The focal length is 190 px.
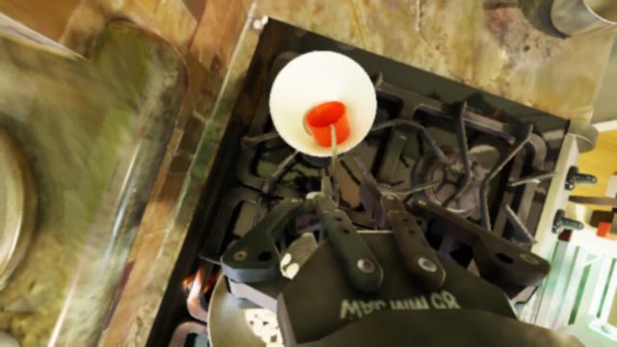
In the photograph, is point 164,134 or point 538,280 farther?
point 164,134

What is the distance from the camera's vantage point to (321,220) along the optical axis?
0.340ft

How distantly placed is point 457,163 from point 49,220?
0.467 meters

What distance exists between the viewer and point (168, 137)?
0.575ft

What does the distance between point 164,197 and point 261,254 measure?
29.0 centimetres

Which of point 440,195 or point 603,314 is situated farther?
point 603,314

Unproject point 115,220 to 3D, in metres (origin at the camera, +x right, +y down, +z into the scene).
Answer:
(-0.160, 0.039, 0.154)

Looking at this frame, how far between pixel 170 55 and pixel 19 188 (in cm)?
14.9

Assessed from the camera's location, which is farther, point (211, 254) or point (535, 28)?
point (535, 28)

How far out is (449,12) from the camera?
1.091 feet

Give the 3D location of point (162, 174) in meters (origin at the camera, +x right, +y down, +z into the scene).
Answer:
(-0.211, 0.002, 0.268)

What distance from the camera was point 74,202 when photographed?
149 millimetres

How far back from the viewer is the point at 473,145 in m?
0.321

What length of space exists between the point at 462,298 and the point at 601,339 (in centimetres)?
60.5

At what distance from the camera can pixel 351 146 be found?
7.72 inches

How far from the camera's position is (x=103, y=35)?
0.154m

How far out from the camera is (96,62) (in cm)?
15.3
